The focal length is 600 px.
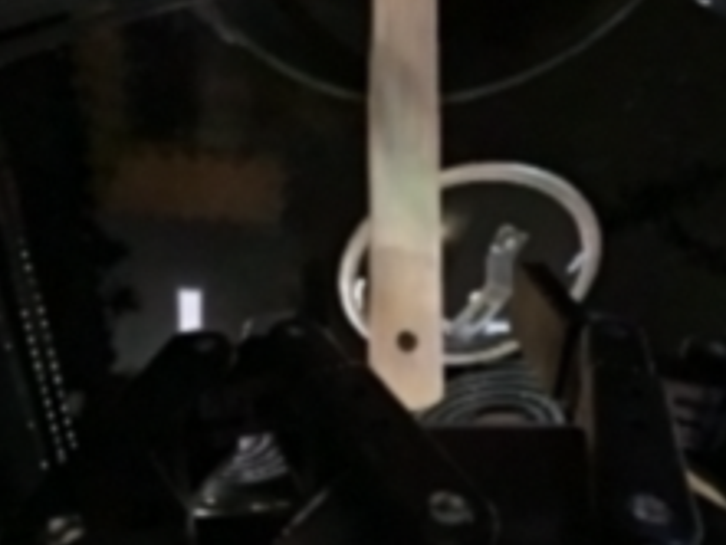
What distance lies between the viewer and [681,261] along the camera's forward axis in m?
0.440

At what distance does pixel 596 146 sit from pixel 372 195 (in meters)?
0.225

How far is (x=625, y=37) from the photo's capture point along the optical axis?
0.335 metres

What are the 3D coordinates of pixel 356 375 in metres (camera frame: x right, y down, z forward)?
(-0.002, 0.018, 0.101)

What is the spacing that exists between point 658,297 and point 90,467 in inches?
18.00

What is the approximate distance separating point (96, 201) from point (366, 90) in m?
0.231

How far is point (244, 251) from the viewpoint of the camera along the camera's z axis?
401 millimetres

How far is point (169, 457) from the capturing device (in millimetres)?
95

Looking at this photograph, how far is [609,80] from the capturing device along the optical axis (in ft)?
1.147

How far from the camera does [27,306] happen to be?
1.337 ft

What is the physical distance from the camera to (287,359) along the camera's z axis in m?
0.113

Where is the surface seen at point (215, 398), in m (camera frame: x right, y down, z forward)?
(-0.030, 0.025, 0.115)

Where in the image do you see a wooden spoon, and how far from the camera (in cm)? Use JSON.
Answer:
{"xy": [399, 231], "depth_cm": 20.5}

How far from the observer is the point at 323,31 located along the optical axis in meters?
0.247
